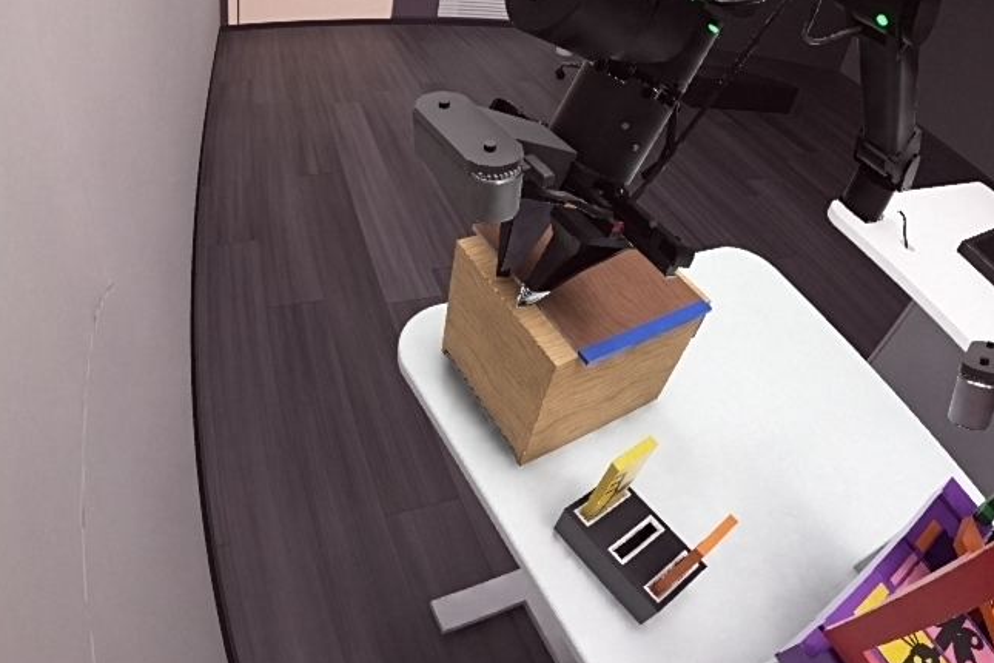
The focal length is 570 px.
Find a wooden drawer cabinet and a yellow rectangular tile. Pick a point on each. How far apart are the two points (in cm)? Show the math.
Wooden drawer cabinet: at (524, 413), depth: about 37.2 cm
Yellow rectangular tile: at (618, 474), depth: about 30.4 cm
Difference in the image plane: about 5.6 cm
Depth difference = 37.2 - 30.4 = 6.8 cm
Distance = sqrt(difference in the image plane^2 + depth difference^2) = sqrt(5.6^2 + 6.8^2) = 8.8 cm
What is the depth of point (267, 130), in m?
1.97
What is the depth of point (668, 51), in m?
0.26
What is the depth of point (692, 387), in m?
0.49
